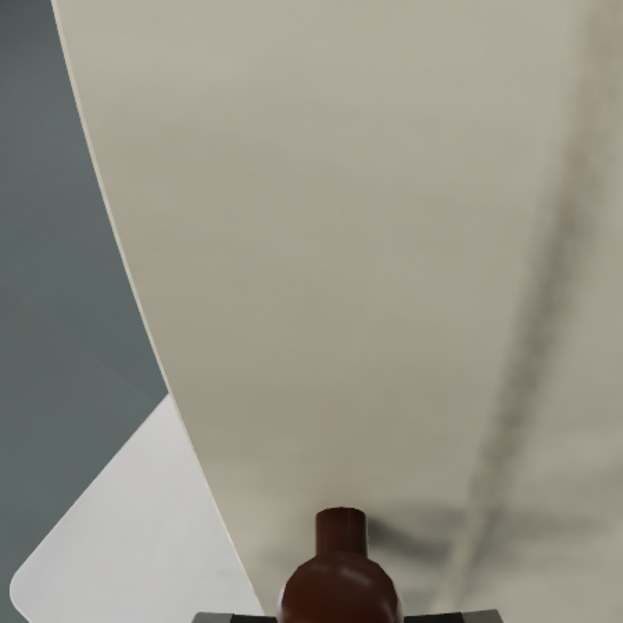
the depth at the surface at (325, 364)? Reply in plain English. The camera depth at the surface at (325, 364) is 5.4 centimeters.
camera to the surface at (390, 468) distance pls
Reply in plain English. The range from the camera to the surface at (390, 468) is 6.7 centimeters.
What depth would a depth sensor at the camera report for the surface at (140, 439)? Reply in plain English. The range from the camera to the surface at (140, 439) is 66.9 centimeters.
The surface at (497, 182) closer than 2 centimeters to the lens? (yes/no) no
